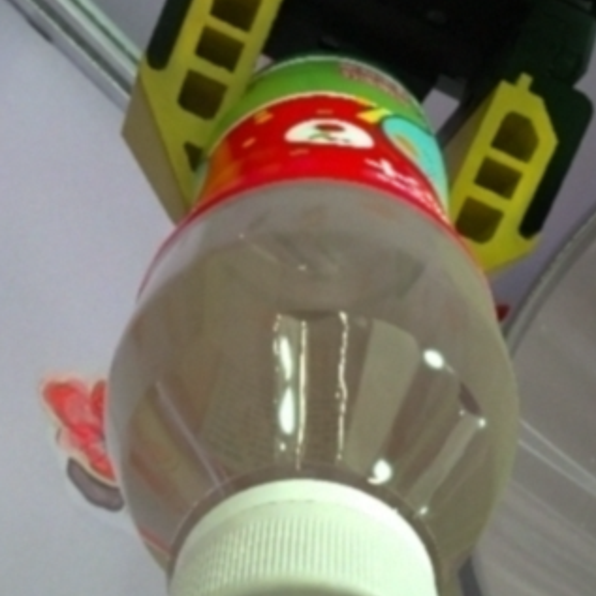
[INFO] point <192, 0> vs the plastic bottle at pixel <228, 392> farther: point <192, 0>
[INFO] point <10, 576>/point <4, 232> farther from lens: point <4, 232>
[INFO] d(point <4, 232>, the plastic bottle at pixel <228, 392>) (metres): 0.640
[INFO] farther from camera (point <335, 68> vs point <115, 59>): point <115, 59>
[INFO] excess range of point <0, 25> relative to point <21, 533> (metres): 0.162
